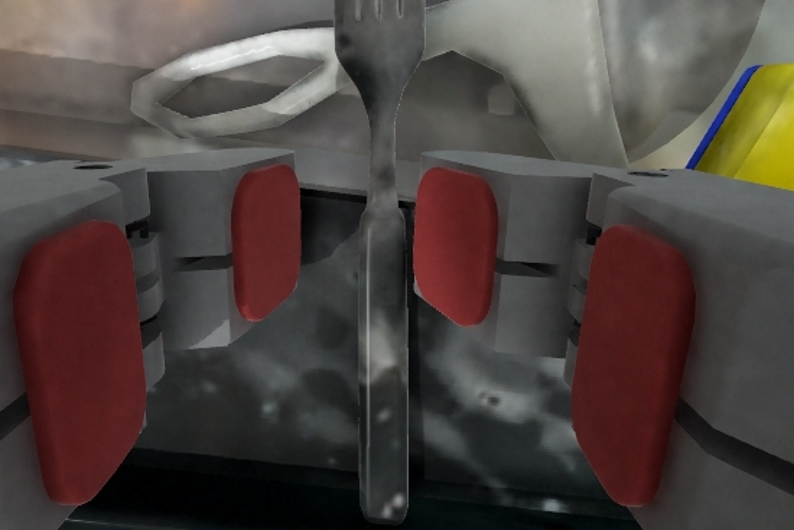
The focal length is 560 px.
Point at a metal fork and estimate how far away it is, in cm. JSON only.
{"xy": [383, 260], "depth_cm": 14.7}
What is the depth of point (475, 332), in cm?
11.4
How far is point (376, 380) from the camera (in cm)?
15.5
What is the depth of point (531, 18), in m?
0.161
